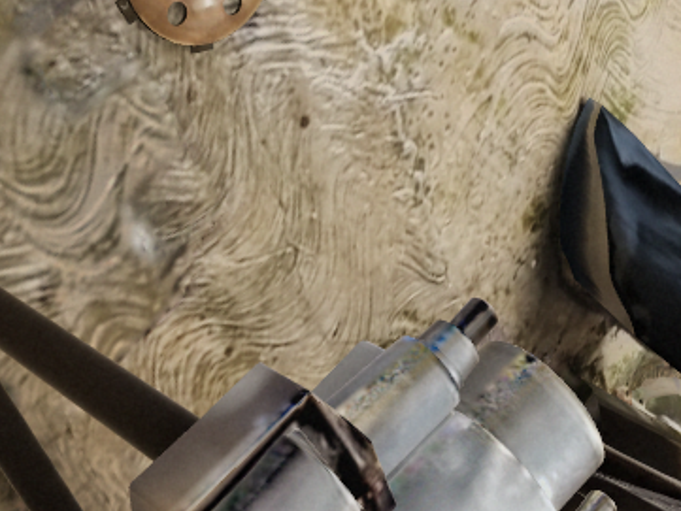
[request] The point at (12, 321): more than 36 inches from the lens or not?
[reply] No
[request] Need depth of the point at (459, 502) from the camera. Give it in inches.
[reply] 15.0 inches
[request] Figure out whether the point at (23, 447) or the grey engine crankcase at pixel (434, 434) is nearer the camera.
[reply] The grey engine crankcase at pixel (434, 434)
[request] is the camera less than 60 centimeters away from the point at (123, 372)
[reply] Yes
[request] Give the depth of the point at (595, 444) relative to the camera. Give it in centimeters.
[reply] 41.3 centimeters
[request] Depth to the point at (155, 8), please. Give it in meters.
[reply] 0.574 meters
